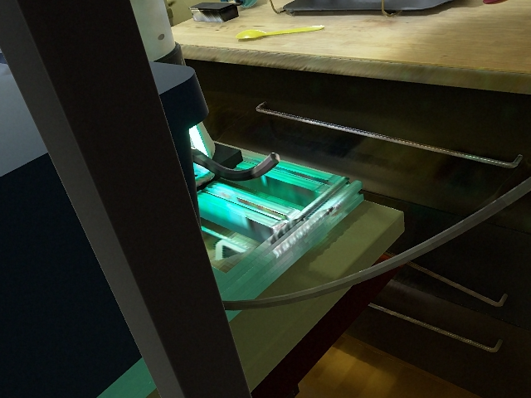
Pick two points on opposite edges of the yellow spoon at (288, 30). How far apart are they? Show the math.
True span ~ 15.5 cm
Opposite edges: (236, 34), (321, 29)
Apparent span = sqrt((321 - 236)**2 + (34 - 29)**2) = 85 px
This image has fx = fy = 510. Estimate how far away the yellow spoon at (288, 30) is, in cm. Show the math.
Depth = focal length * true span / apparent span = 510 * 15.5 / 85 = 93.0 cm
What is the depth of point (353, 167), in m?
0.921
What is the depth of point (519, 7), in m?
0.814
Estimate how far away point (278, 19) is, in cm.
101.6
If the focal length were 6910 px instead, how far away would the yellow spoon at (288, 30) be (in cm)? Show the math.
Depth = focal length * true span / apparent span = 6910 * 15.5 / 85 = 1260.1 cm
